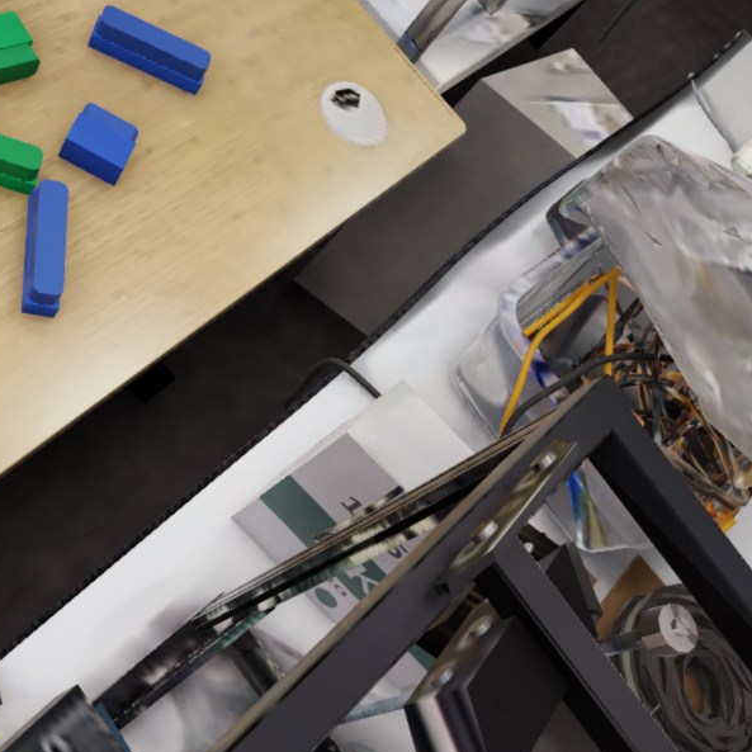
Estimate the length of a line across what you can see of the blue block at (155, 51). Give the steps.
Real size: about 12.5 cm
Opposite edges: (95, 23), (204, 74)
Size in the image = sqrt((204 - 95)^2 + (74 - 23)^2) = 120 px
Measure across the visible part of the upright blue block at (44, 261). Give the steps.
Real size: about 13.1 cm
Opposite edges: (41, 315), (50, 180)
Size in the image = sqrt((50 - 41)^2 + (315 - 180)^2) = 135 px
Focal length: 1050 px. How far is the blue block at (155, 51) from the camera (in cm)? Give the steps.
Depth = focal length * real size / size in the image = 1050 * 12.5 / 120 = 109.4 cm
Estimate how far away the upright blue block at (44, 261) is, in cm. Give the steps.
Depth = focal length * real size / size in the image = 1050 * 13.1 / 135 = 101.9 cm
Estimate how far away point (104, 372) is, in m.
0.985
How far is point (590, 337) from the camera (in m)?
1.048
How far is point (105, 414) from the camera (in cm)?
181.7
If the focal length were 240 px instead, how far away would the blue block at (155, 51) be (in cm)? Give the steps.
Depth = focal length * real size / size in the image = 240 * 12.5 / 120 = 25.0 cm
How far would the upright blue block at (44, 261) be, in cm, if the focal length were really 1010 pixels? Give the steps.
Depth = focal length * real size / size in the image = 1010 * 13.1 / 135 = 98.0 cm
